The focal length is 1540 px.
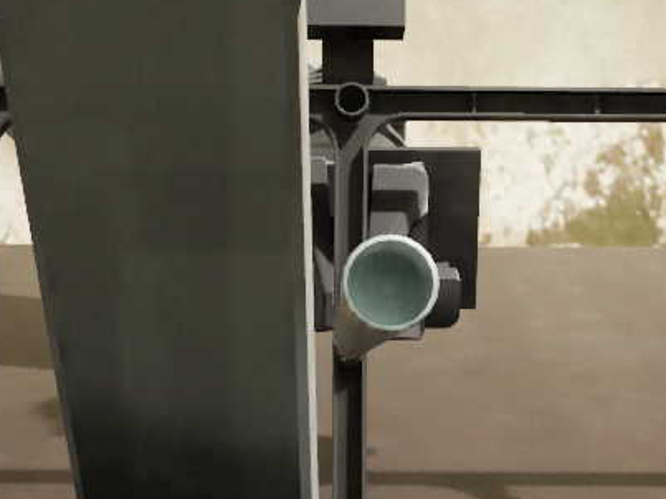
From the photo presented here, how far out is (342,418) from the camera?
1.706ft

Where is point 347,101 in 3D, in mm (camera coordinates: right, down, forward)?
(5, -51, 530)

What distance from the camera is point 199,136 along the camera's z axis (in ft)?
0.20

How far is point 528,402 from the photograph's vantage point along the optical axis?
0.73 meters

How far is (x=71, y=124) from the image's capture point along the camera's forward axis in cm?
6.0

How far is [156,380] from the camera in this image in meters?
0.07

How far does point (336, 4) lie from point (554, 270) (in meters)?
0.46

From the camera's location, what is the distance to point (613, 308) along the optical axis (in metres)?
0.90

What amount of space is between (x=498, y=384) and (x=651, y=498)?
154 mm

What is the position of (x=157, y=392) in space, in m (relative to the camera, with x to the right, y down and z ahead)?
(-0.008, 0.006, 0.069)

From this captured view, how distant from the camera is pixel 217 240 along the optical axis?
63 millimetres

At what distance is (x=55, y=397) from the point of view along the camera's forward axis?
736mm

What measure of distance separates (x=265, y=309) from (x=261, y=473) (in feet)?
0.03

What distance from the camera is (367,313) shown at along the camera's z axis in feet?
0.48

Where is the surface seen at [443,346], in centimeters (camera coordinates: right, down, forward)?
(5.9, 5.2, 82.3)

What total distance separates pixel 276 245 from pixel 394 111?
470mm
